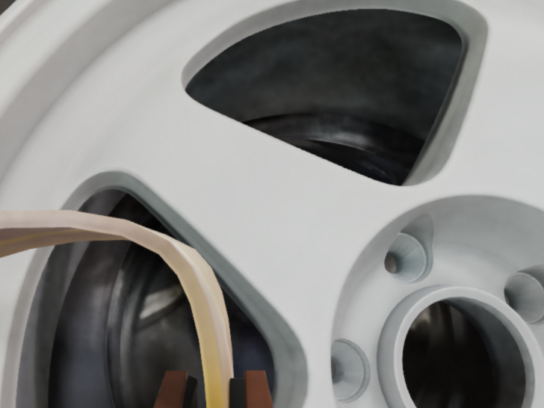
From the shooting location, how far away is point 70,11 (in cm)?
21.4

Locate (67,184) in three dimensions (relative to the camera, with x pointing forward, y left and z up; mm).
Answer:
(231, 91, 8)

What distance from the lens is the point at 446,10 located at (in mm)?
310

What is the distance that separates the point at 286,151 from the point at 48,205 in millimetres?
108

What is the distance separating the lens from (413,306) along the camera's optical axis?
256mm

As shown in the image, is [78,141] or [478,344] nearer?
[78,141]

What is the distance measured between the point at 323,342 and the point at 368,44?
0.754ft

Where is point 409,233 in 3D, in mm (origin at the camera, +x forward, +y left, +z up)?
(286, -72, -15)

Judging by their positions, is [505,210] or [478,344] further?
[478,344]

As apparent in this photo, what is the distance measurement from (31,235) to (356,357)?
19.6 cm

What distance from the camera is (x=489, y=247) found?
280mm

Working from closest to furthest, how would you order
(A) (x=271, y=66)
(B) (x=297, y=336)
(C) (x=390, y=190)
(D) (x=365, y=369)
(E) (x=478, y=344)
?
(B) (x=297, y=336) < (C) (x=390, y=190) < (D) (x=365, y=369) < (A) (x=271, y=66) < (E) (x=478, y=344)

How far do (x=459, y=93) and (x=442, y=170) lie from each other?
0.060 metres

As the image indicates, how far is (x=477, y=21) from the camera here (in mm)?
301

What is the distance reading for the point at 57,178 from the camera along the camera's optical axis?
22.9 centimetres

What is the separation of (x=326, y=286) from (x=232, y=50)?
0.525 feet

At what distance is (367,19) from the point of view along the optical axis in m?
0.334

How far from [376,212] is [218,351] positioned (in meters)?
0.151

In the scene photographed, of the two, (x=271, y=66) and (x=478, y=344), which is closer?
(x=271, y=66)

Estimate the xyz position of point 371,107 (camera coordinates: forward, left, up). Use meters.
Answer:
(0.476, -0.088, 0.086)

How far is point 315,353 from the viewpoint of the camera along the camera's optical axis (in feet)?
0.701

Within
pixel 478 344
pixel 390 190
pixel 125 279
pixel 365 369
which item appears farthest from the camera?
pixel 478 344

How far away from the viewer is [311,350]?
21.4 cm
